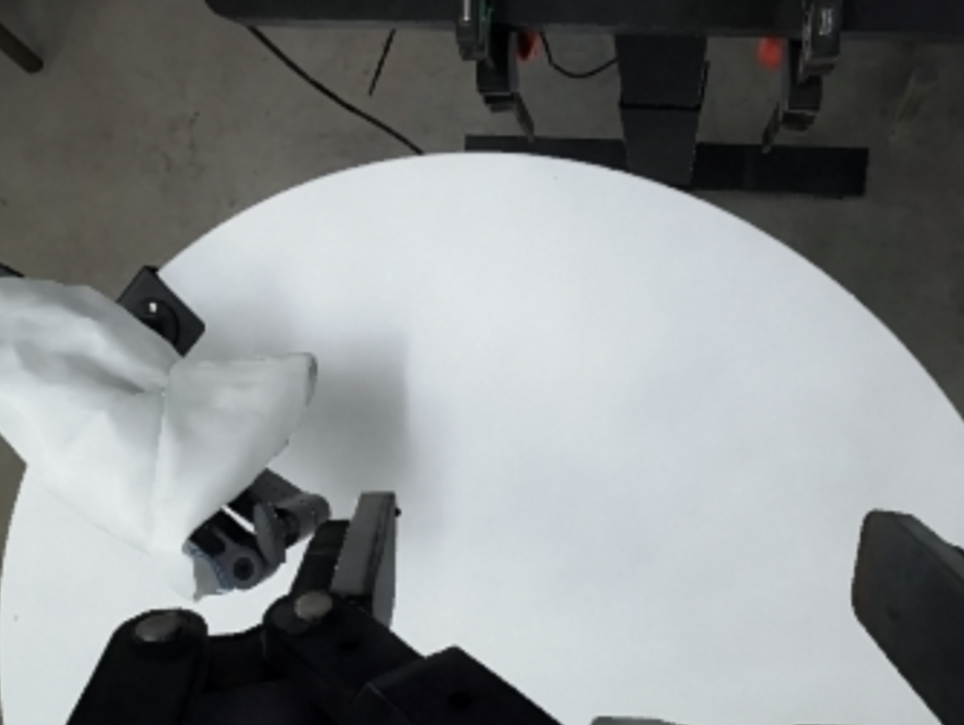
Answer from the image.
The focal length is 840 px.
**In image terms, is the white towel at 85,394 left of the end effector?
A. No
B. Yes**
B. Yes

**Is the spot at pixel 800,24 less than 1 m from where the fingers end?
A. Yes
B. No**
A. Yes

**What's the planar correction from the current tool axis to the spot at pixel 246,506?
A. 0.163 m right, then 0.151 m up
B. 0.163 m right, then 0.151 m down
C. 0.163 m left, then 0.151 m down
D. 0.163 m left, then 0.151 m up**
C. 0.163 m left, then 0.151 m down

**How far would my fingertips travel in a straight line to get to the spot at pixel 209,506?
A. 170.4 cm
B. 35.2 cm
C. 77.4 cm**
B. 35.2 cm

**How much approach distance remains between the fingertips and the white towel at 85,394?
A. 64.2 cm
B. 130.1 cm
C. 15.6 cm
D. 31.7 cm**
D. 31.7 cm

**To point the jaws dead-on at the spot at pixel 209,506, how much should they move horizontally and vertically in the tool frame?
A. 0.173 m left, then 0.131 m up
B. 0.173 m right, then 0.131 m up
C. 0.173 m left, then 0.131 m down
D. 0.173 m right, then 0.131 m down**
C. 0.173 m left, then 0.131 m down

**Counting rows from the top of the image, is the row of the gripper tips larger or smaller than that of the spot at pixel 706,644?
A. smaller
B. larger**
A. smaller

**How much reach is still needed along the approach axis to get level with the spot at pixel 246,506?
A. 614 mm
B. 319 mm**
B. 319 mm

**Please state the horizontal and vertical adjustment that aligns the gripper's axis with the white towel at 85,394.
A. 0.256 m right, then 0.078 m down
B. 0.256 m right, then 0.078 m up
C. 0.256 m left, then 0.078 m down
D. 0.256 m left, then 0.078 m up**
C. 0.256 m left, then 0.078 m down

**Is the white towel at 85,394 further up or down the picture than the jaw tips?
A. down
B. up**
B. up

